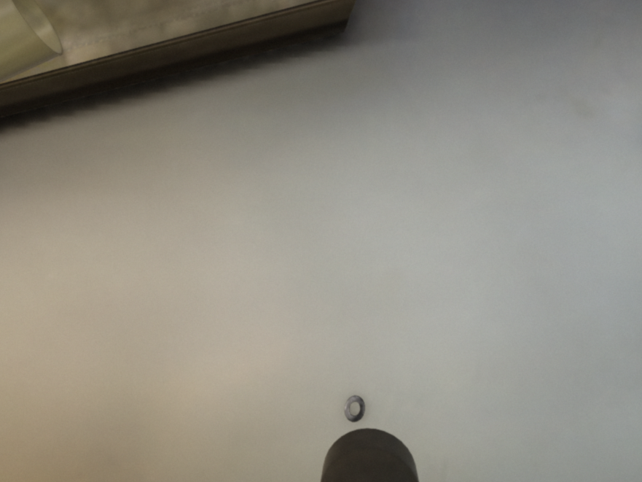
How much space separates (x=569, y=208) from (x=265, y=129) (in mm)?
199

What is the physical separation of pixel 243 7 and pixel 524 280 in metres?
0.262

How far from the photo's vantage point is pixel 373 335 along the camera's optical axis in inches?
13.63

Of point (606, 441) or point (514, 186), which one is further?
point (514, 186)

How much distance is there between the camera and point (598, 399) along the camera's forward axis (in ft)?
1.068

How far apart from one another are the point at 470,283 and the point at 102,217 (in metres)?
0.241

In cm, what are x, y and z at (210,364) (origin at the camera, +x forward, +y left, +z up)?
(35.3, 6.8, -7.6)

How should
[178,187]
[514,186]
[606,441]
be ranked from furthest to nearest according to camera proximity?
[178,187], [514,186], [606,441]

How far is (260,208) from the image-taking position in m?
0.370

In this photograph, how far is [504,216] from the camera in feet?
1.158

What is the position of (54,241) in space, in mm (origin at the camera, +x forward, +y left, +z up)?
(381, 176, 0)

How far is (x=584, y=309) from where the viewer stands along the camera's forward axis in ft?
1.104

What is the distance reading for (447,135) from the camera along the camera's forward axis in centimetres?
36.7

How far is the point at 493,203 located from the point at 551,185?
0.121ft

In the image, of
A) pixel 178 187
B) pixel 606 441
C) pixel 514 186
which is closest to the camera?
pixel 606 441

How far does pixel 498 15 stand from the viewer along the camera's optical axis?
381mm

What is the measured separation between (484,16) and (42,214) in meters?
0.323

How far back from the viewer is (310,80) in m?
0.385

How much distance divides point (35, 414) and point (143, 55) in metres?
0.233

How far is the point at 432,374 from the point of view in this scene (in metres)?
0.338

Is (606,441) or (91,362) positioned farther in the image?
(91,362)

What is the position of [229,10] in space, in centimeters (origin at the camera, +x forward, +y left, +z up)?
(40.0, 6.4, 16.0)

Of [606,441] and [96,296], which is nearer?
[606,441]
